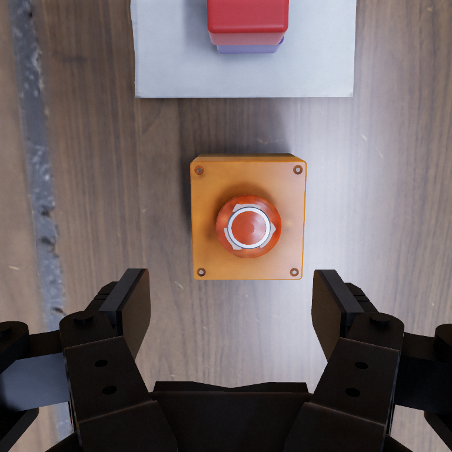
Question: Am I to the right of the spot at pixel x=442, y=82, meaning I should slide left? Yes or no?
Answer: no

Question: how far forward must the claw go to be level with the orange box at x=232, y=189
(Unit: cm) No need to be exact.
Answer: roughly 11 cm

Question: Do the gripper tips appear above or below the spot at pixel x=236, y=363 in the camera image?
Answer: above

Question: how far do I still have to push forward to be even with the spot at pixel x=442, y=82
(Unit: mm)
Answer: roughly 178 mm

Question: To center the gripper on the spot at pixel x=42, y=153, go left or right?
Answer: left

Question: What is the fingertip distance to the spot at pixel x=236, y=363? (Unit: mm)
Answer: roughly 225 mm

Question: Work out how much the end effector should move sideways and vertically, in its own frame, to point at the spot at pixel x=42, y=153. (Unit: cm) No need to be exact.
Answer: 14 cm to the left / 4 cm up

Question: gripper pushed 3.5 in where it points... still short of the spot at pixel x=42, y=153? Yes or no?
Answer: yes

